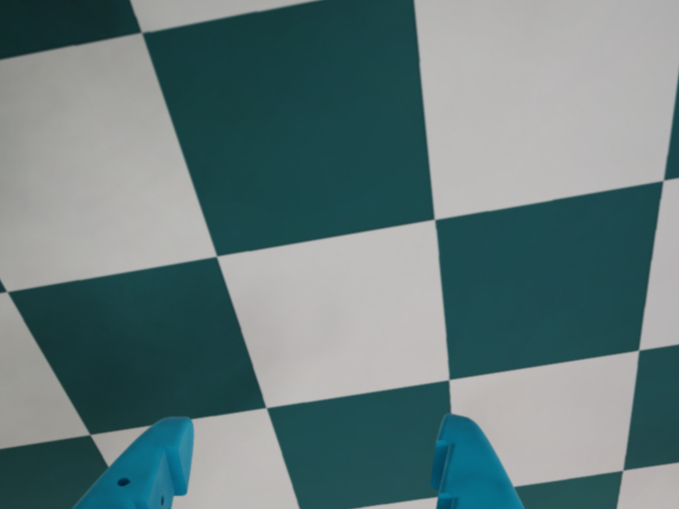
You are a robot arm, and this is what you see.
Looking at this photo, is the spot at pixel (x=269, y=456) or the spot at pixel (x=6, y=184) farther from where the picture was taken? Answer: Looking at the spot at pixel (x=269, y=456) and the spot at pixel (x=6, y=184), the one further back is the spot at pixel (x=269, y=456).
Who's farther from the camera here, the spot at pixel (x=115, y=279) or the spot at pixel (x=628, y=63)? Answer: Seen from the camera, of the spot at pixel (x=115, y=279) and the spot at pixel (x=628, y=63) the further one is the spot at pixel (x=115, y=279).
Tell me how far into the scene the spot at pixel (x=231, y=141) sits, measured from the camera. Give it in centimetres. Answer: The camera is separated from the spot at pixel (x=231, y=141) by 15.1 cm.
What's the depth of the spot at pixel (x=156, y=212) in this frame in centimetres? Answer: The spot at pixel (x=156, y=212) lies at roughly 16.0 cm from the camera.
Depth of the spot at pixel (x=170, y=278) from the viewer in centimetres? Answer: From the look of it, the spot at pixel (x=170, y=278) is 17.1 cm from the camera.
how far is the spot at pixel (x=115, y=279) from the spot at pixel (x=269, y=456) in real life
Give it in centimetres. Answer: Going straight from the spot at pixel (x=269, y=456) to the spot at pixel (x=115, y=279) covers 8.2 cm.
